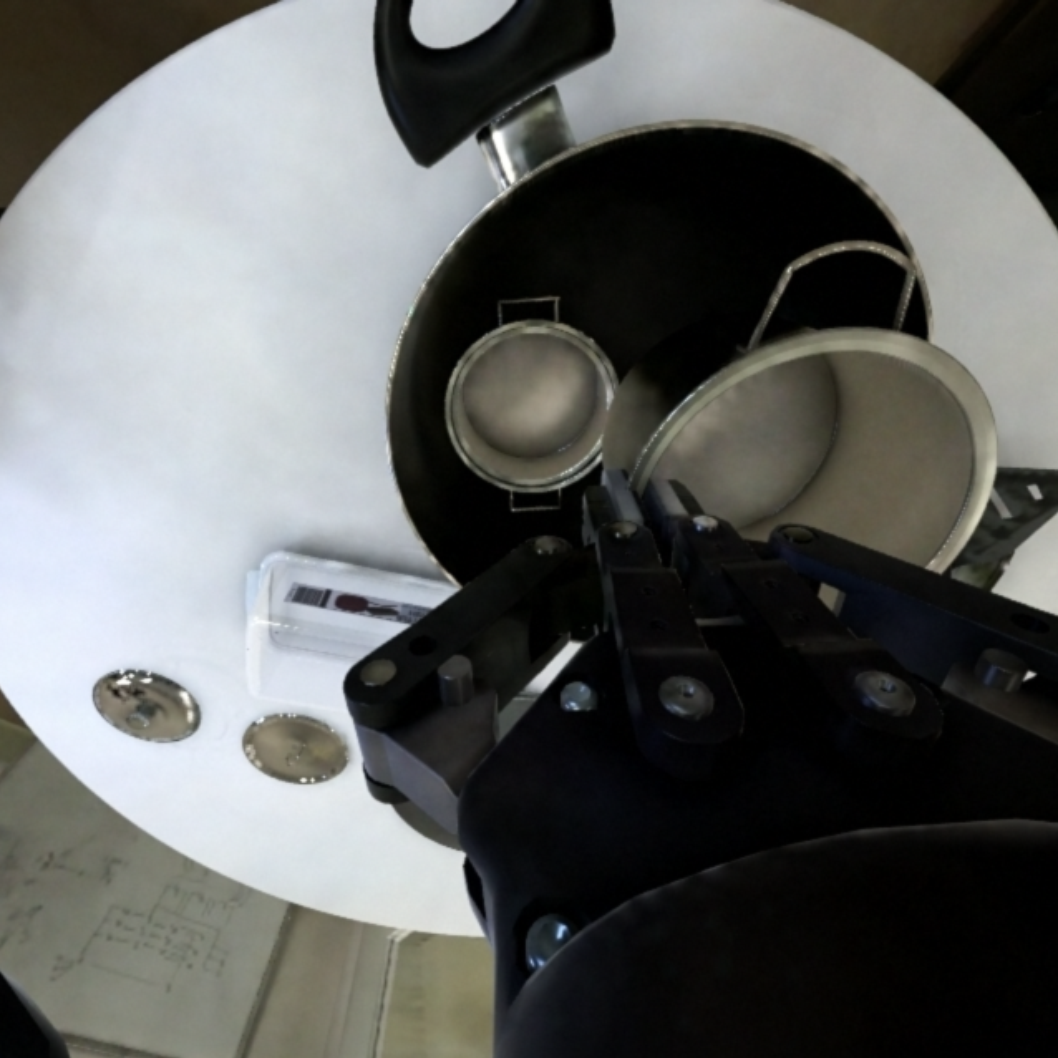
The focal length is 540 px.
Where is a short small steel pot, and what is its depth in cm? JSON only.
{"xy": [541, 436], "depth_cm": 35.0}
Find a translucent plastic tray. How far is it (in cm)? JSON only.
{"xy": [252, 581], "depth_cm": 39.1}
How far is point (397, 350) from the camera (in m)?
0.22
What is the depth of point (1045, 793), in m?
0.07
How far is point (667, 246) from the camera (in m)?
0.30
